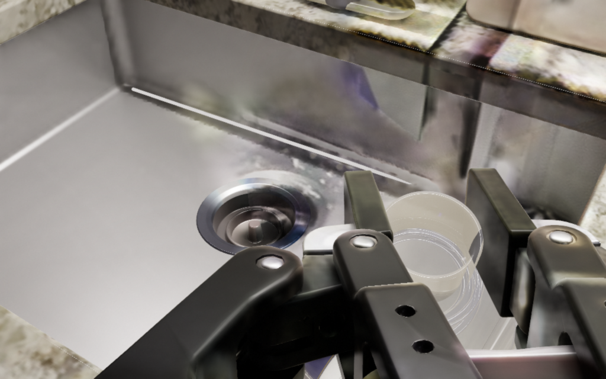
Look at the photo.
> Which is farther from the spot the photo was taken from, point (58, 4) or point (588, 87)?
point (58, 4)
> What's the range from the camera to point (48, 303)? No need to be exact.
about 59 centimeters
> What's the camera depth reading for point (317, 53)? No need to be exact.
about 66 centimeters
> quick q: point (231, 134) under 40 centimeters from the cam?
no
> Point (297, 65) — depth? No need to be exact.
about 69 centimeters
> How far off is point (48, 216) from whoever took this picture? No need to be exact.
about 68 centimeters
